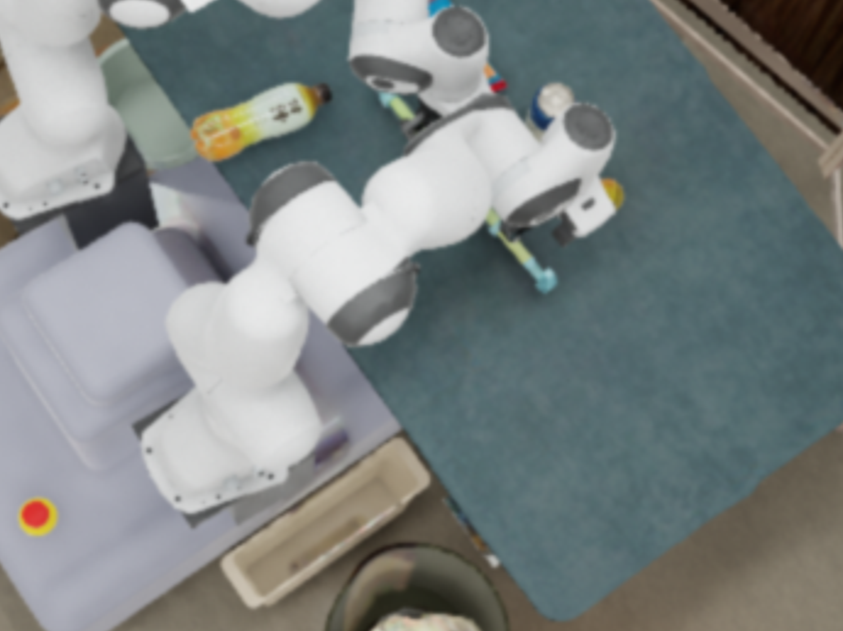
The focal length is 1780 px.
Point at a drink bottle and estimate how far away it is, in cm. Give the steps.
Location: (243, 133)
Edges: (195, 144), (319, 94)
Size in the image = sqrt((319 - 195)^2 + (144 - 94)^2) = 134 px
True size: about 20.0 cm
Distance from the camera = focal length * true size / size in the image = 1780 * 20.0 / 134 = 265.7 cm
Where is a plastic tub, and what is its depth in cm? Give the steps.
Location: (289, 536)
Edges: (235, 589), (420, 460)
Size in the image = sqrt((420 - 235)^2 + (589 - 460)^2) = 226 px
True size: about 37.6 cm
Distance from the camera = focal length * true size / size in the image = 1780 * 37.6 / 226 = 296.1 cm
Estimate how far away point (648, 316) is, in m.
2.675
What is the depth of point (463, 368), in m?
2.623
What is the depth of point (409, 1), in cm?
231.1
